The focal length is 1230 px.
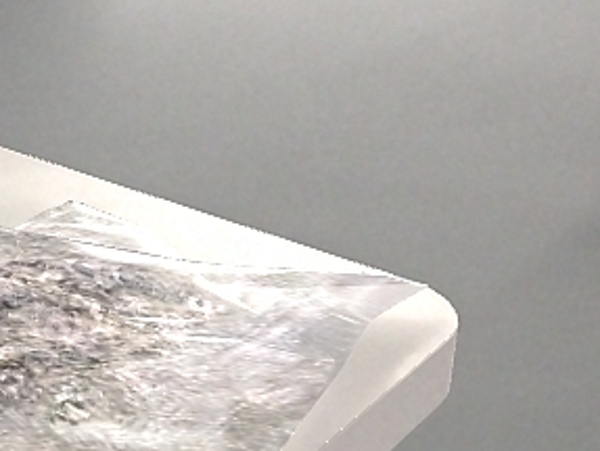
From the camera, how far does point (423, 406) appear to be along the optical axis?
402 mm

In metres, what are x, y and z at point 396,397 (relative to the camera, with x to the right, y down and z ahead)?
(0.030, 0.053, 0.380)

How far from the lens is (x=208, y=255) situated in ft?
1.482

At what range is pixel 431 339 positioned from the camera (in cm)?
40.4

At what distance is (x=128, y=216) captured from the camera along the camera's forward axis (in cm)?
48.0

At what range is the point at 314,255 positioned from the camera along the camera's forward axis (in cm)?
45.7

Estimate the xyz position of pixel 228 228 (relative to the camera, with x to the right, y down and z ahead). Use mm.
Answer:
(-27, 1, 474)

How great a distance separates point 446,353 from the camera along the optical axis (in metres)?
0.406

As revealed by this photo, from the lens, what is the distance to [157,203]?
492 mm

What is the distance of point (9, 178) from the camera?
50.8 centimetres

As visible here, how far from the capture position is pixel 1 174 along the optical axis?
51.1 centimetres
